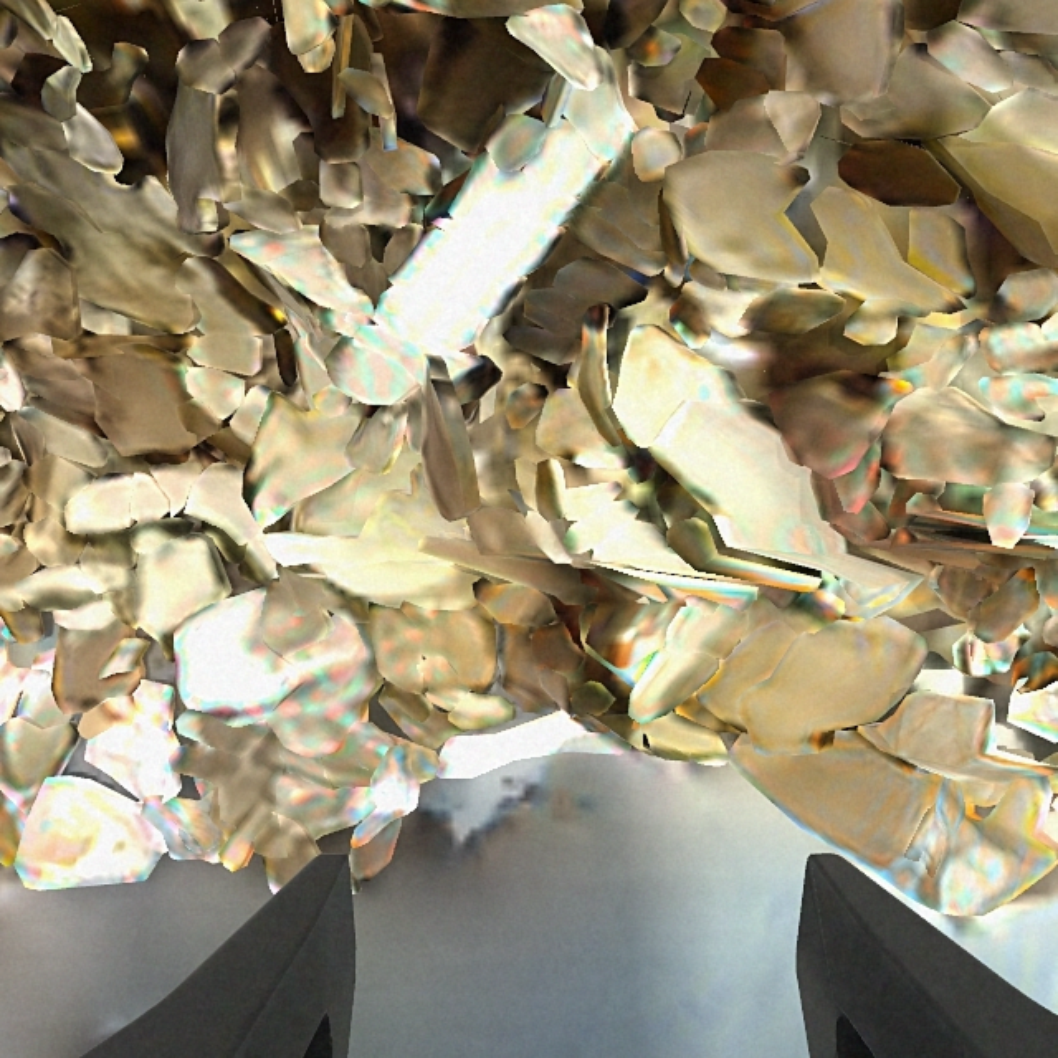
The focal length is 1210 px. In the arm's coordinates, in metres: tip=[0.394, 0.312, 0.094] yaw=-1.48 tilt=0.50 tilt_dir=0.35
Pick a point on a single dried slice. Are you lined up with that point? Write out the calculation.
Single dried slice: pixel (133, 751)
Spot straight below the gripper: (639, 754)
Gap right in the picture ≈ -0.101 m
Gap up in the picture ≈ 0.000 m
Picture right, in the arm's axes = (cos(yaw), sin(yaw)) = (cos(-1.48), sin(-1.48)) = (0.091, -0.996)
Picture up, in the arm's axes = (-sin(yaw), cos(yaw)) = (0.996, 0.091)
Move = gap right × picture right + gap up × picture up = -0.101 × (0.091, -0.996) + 0.000 × (0.996, 0.091) = (-0.009, 0.101) m
New position = tip + move = (0.394, 0.312) + (-0.009, 0.101) = (0.385, 0.413) m
Distance to move = √((-0.009)² + 0.101²) = 0.101 m
Lined up (within 0.02 m)? 0.101 ≥ 0.02, so no
